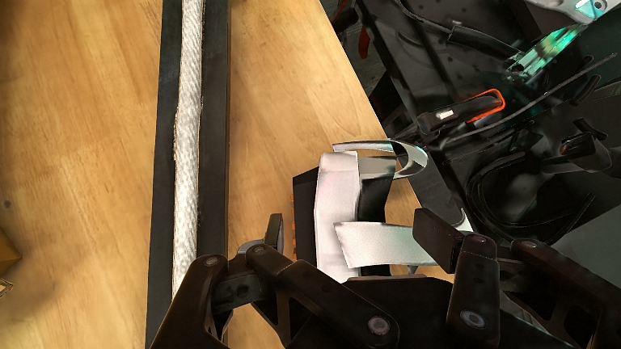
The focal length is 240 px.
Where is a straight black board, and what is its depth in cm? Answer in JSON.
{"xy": [209, 221], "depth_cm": 22.3}
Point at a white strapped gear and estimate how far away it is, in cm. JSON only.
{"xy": [344, 250], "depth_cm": 18.6}
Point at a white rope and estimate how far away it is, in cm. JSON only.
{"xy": [184, 252], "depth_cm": 20.6}
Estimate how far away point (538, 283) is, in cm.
10.1
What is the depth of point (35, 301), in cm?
26.0
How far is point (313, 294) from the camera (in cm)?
7.1
